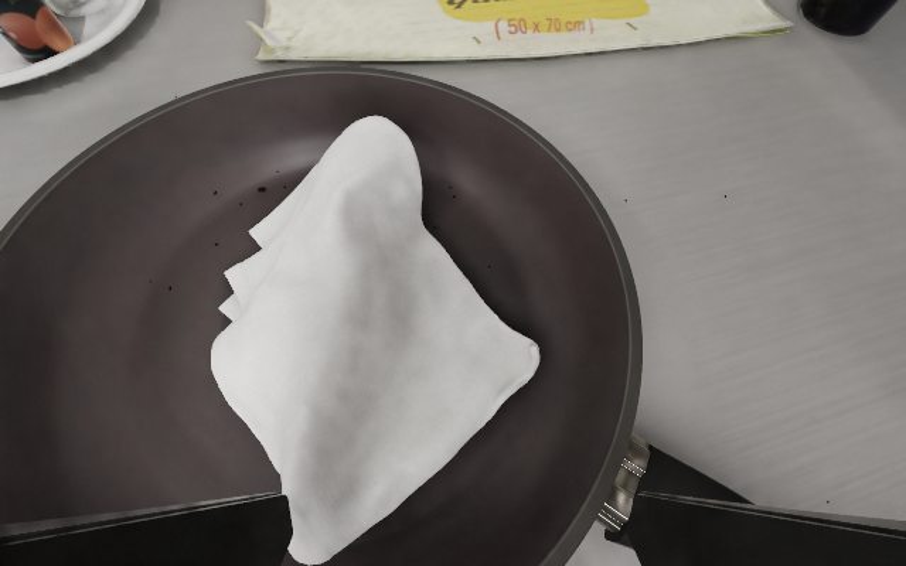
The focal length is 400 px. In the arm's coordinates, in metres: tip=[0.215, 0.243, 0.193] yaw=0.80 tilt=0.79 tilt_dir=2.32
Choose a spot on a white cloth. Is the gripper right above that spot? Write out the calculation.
White cloth: pixel (329, 310)
Going straight down, the gripper lands at: (442, 498)
Error right in the picture ≈ -0.053 m
Error up in the picture ≈ 0.076 m
Picture right, in the arm's axes = (cos(yaw), sin(yaw)) = (cos(0.80), sin(0.80)) = (0.697, 0.717)
Picture up, in the arm's axes = (-sin(yaw), cos(yaw)) = (-0.717, 0.697)
Move = error right · picture right + error up · picture up = -0.053 · (0.697, 0.717) + 0.076 · (-0.717, 0.697) = (-0.091, 0.015) m
New position = tip + move = (0.215, 0.243) + (-0.091, 0.015) = (0.124, 0.258) m
Distance to move = √((-0.091)² + 0.015²) = 0.092 m
Lined up (within 0.02 m)? 0.092 ≥ 0.02, so no
